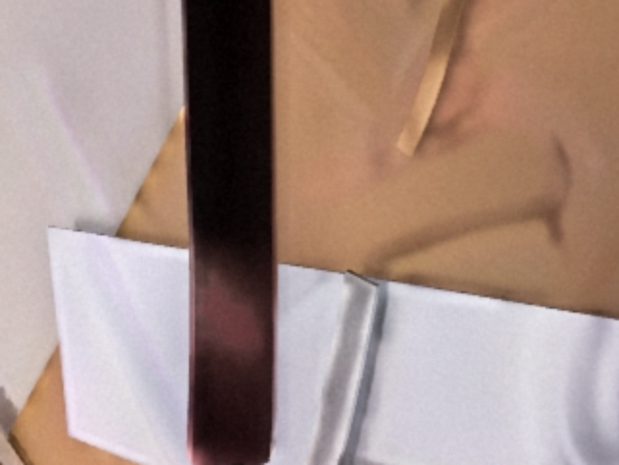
camera proximity the spot at <272, 166> vs the curled tan strips at <454, 10>: spot at <272, 166>
camera proximity the spot at <303, 163> vs the spot at <195, 155>: spot at <195, 155>
camera proximity the short grey strip at <357, 303> vs the spot at <166, 346>: short grey strip at <357, 303>
camera proximity the spot at <602, 367> vs the spot at <367, 427>: spot at <602, 367>
depth at the spot at <483, 305> (inches): 9.7
the curled tan strips at <454, 10> to the spot at <483, 305> dist (inches): 2.3
direct distance the spot at <272, 166>–the short grey strip at <357, 303> (inches): 7.1
d(the spot at <303, 163>, the spot at <367, 427>) (inches): 2.5
